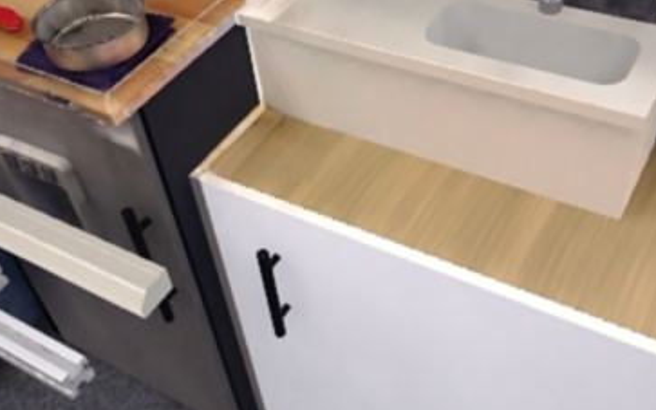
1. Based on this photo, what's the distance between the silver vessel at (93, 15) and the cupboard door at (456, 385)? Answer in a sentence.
The 3D distance between the silver vessel at (93, 15) and the cupboard door at (456, 385) comes to 19.1 inches.
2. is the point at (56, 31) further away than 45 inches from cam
No.
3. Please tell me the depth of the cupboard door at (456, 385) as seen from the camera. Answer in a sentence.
Relative to the camera, the cupboard door at (456, 385) sits at a depth of 28.5 inches.
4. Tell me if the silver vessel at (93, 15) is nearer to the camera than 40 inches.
Yes.
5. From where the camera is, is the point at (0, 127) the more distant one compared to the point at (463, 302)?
Yes.
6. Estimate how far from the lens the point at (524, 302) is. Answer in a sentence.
The depth of the point at (524, 302) is 23.2 inches.
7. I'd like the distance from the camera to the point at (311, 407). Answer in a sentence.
In camera coordinates, the point at (311, 407) has a depth of 36.9 inches.
